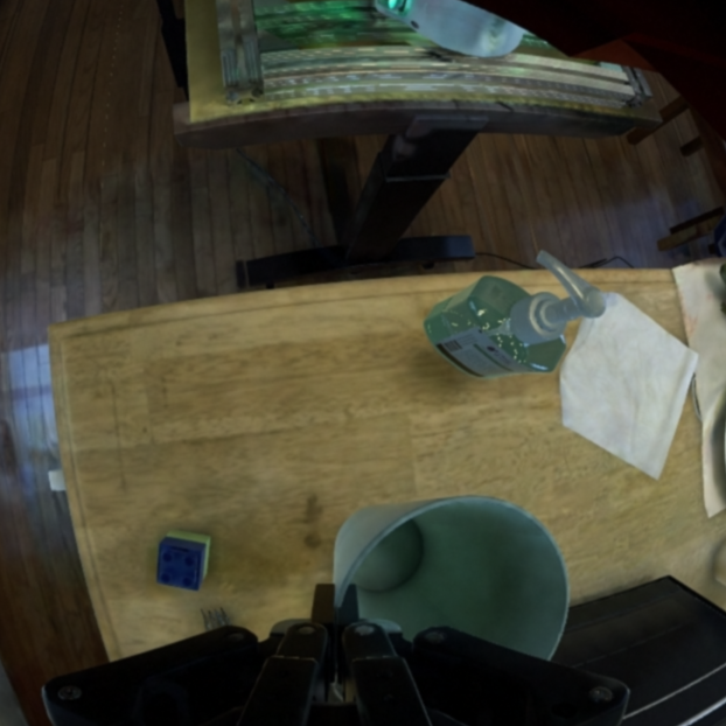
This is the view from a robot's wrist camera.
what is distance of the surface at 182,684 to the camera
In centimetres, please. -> 8.4
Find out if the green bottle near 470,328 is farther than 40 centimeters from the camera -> No.
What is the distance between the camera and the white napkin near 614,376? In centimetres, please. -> 39.5
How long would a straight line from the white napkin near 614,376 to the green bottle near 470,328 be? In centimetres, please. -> 20.3
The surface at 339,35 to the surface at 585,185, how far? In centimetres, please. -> 134.9
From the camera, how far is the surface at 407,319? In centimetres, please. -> 36.7
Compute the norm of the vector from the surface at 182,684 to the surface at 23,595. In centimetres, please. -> 154.1
